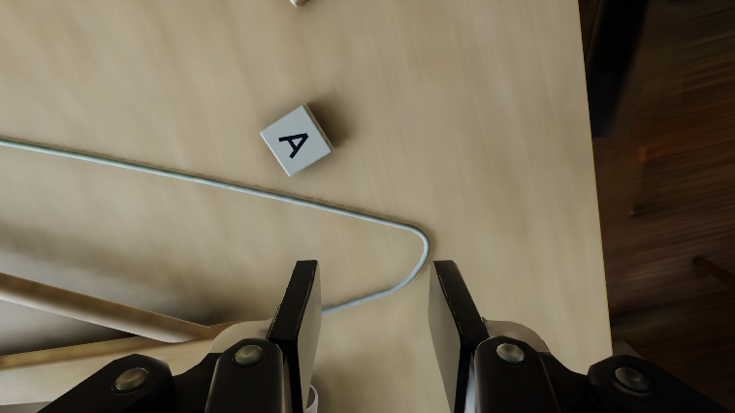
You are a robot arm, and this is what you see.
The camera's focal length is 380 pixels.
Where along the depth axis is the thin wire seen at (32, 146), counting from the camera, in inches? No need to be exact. 6 inches
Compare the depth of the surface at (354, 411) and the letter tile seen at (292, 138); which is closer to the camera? the letter tile seen at (292, 138)
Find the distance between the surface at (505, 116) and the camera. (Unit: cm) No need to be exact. 14 centimetres
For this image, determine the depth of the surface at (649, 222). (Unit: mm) 938 millimetres
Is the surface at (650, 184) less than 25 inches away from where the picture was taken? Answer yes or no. no
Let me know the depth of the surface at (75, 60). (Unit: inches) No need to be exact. 5 inches
